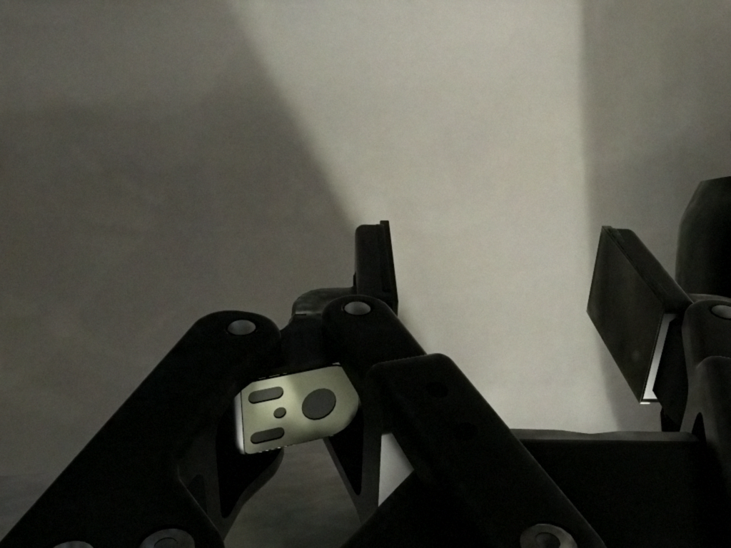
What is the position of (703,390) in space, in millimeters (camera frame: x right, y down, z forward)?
(47, 16, 102)

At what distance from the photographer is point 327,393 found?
0.121m

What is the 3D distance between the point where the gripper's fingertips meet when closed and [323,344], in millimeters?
62

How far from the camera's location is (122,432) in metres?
0.093

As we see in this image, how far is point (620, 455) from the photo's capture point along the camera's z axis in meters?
0.094

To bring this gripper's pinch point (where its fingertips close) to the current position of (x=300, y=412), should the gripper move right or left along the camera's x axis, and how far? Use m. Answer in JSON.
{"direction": "left", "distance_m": 0.039}

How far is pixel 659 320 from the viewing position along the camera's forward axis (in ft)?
0.437

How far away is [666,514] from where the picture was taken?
0.085 m

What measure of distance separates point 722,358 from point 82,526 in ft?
0.281

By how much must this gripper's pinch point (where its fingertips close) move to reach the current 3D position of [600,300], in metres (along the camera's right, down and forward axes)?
(0.024, 0.009, -0.007)

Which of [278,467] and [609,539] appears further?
[278,467]

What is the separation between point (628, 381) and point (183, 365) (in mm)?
89

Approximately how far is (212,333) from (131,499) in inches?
1.40

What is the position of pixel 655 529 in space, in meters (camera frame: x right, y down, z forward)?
(0.033, 0.029, 0.083)

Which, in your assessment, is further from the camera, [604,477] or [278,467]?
[278,467]

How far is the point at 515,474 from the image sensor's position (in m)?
0.081

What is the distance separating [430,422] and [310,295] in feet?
0.175

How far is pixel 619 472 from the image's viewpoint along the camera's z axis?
0.091 metres

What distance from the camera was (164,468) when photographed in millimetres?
87

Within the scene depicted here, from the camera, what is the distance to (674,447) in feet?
0.316

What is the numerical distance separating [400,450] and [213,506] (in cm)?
2.8

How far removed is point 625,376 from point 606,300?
0.019 metres

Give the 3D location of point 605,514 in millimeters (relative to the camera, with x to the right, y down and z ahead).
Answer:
(28, 28, 85)
